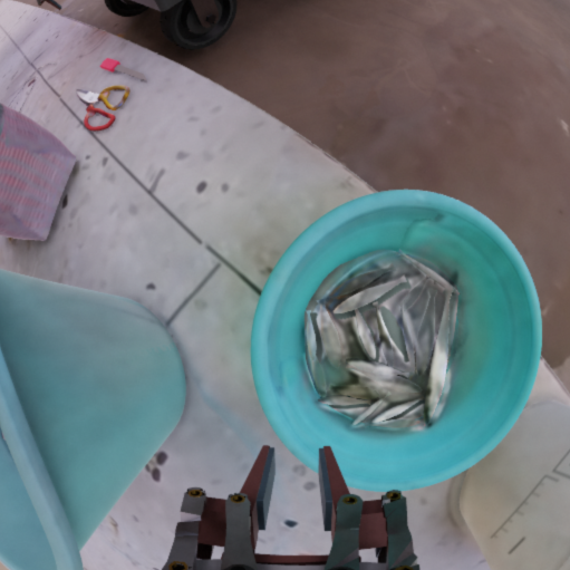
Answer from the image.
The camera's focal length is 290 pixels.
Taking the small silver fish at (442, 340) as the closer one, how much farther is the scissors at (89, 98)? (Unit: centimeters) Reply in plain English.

Roughly 12.1 centimeters.

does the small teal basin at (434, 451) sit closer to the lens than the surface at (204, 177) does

yep

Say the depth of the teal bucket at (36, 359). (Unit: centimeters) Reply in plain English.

About 13.9 centimeters.

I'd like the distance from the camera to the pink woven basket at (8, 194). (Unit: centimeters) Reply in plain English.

Roughly 29.6 centimeters.

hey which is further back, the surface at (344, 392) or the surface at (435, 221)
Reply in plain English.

I'd go with the surface at (344, 392).

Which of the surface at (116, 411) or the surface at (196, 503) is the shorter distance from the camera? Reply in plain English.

The surface at (196, 503), I think.

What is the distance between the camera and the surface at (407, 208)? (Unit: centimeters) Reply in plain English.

Depth: 25.7 centimeters.

